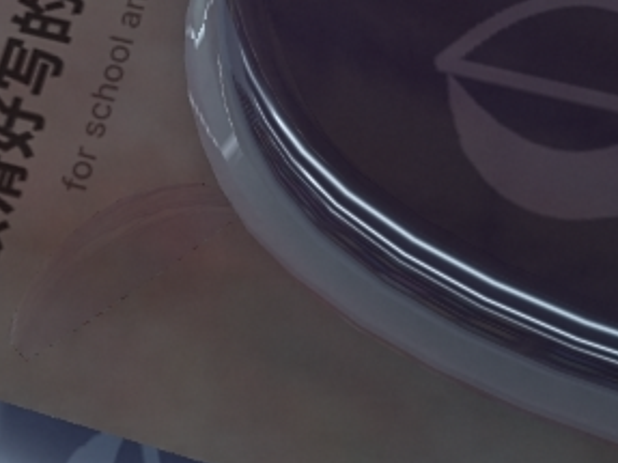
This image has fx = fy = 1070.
The camera sees the correction tape package at (591, 194) at a depth of 85 millimetres.
The distance separating pixel (233, 373) and the correction tape package at (591, 194) is roughly 33 millimetres.
The depth of pixel (115, 72) is 101 millimetres.
